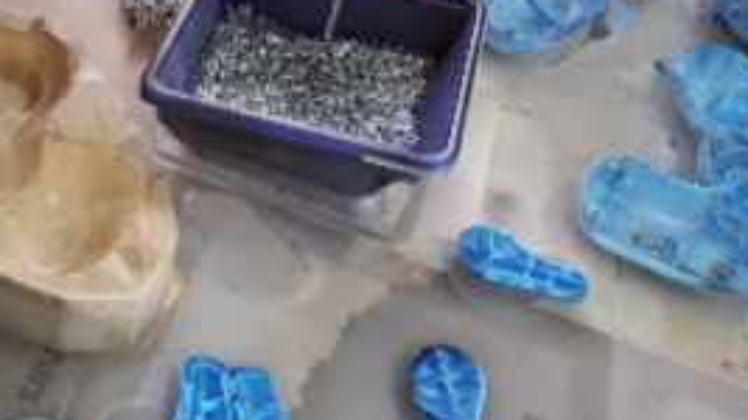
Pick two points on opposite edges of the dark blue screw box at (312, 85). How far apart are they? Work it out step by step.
Physical size ≈ 16.5 cm
Edges: (154, 52), (467, 118)
Size in the image = √((467 − 154)² + (118 − 52)²) = 320 px
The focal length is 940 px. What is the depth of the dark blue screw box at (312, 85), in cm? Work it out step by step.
Distance = focal length × physical size ÷ size in the image = 940 × 16.5 ÷ 320 = 48.5 cm
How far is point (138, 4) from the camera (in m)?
0.58
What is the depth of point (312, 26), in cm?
57.8
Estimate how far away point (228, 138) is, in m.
0.49
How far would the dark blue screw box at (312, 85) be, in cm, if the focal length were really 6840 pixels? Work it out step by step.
Distance = focal length × physical size ÷ size in the image = 6840 × 16.5 ÷ 320 = 352.7 cm
